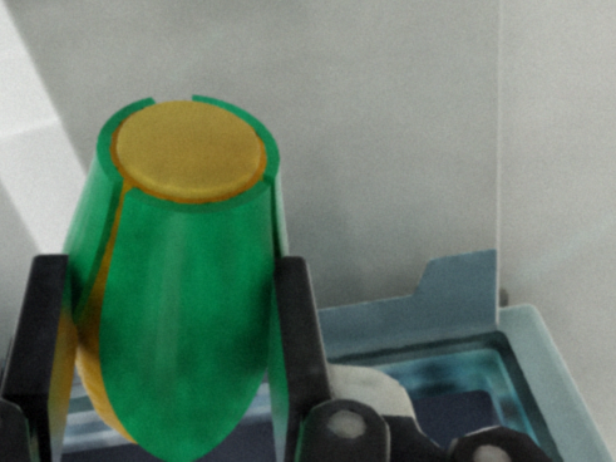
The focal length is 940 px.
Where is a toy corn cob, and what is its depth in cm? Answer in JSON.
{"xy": [148, 374], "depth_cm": 16.2}
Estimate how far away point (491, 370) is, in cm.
25.5
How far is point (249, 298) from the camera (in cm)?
15.9
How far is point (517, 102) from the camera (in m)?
0.259
